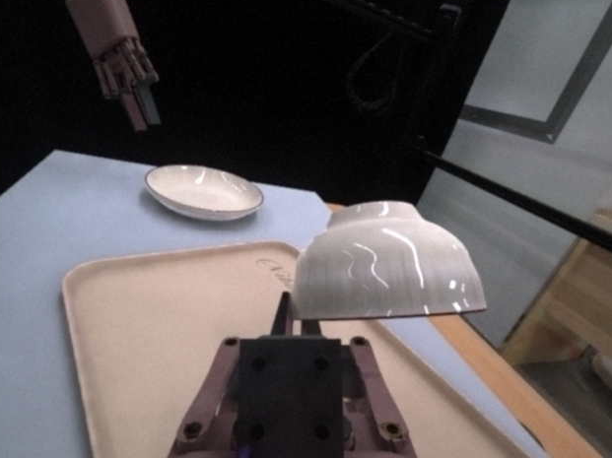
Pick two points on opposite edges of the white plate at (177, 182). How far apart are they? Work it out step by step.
Actual size ≈ 17.7 cm
Edges: (145, 181), (260, 204)
Size in pixels = √((260 − 145)² + (204 − 181)²) = 117 px
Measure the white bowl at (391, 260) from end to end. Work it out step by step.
Actual size ≈ 9.4 cm
Edges: (295, 265), (469, 255)
Size in pixels = √((469 − 295)² + (265 − 255)²) = 174 px
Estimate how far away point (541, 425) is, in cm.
32.8
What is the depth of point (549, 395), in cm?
128.8
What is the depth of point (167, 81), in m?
1.257
